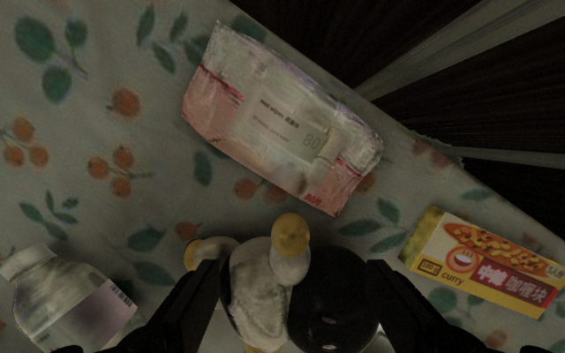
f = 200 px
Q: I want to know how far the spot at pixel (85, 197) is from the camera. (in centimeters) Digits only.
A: 19.8
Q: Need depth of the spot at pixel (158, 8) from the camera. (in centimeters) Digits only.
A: 16.8
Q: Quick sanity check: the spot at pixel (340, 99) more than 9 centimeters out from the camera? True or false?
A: True
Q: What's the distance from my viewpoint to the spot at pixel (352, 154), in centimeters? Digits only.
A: 17.2
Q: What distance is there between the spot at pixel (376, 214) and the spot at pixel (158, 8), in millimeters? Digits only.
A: 274
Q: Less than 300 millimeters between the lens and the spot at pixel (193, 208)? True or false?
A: True
